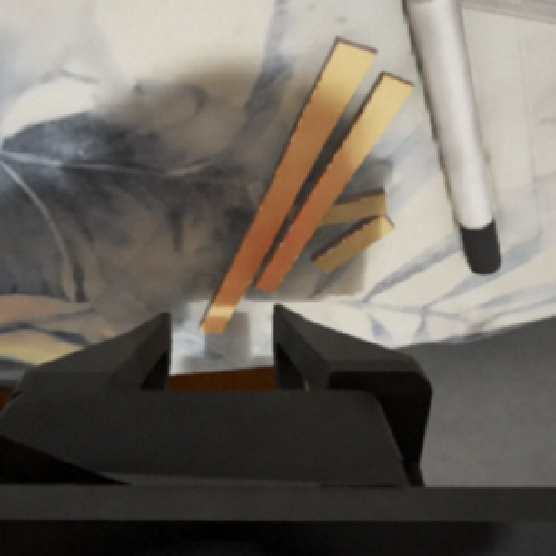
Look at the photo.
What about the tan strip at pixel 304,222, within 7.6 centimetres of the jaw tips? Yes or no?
Yes
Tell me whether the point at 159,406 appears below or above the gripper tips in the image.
Below
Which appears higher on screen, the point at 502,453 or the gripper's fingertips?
The gripper's fingertips
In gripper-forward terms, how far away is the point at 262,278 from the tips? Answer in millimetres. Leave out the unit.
28
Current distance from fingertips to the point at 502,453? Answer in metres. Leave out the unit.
0.168
